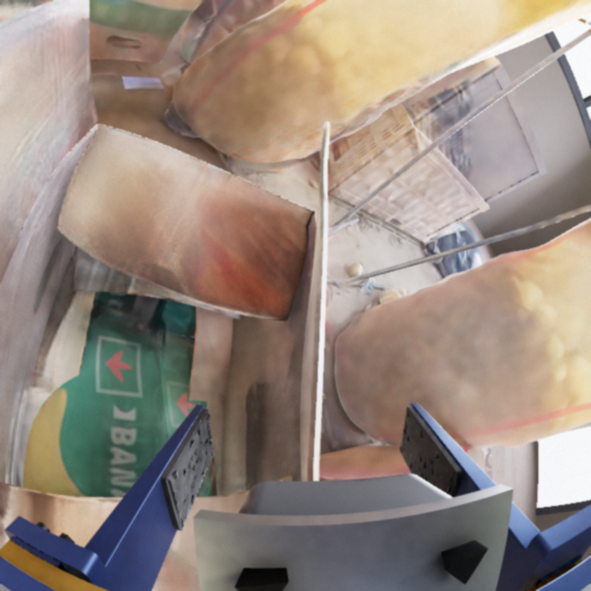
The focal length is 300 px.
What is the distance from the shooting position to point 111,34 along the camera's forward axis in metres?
0.363

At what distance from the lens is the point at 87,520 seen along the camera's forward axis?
0.421 feet

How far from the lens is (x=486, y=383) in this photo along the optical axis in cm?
32.4

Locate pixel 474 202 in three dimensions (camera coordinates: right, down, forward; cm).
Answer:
(57.7, -30.0, 83.0)

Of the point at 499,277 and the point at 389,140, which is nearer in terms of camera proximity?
the point at 499,277

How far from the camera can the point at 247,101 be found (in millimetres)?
408

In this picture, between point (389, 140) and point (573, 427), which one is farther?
point (389, 140)

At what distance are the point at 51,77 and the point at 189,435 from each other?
8.69 inches

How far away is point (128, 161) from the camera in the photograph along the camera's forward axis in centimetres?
22.1

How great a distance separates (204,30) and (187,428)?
33.81 inches

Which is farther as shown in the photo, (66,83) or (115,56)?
(115,56)

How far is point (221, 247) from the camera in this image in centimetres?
26.7

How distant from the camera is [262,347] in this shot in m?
0.364

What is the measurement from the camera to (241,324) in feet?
1.375

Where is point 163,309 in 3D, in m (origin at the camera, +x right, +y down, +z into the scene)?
(-0.183, 0.020, 0.394)

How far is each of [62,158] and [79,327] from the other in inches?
8.31

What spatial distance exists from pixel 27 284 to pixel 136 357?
0.610 ft
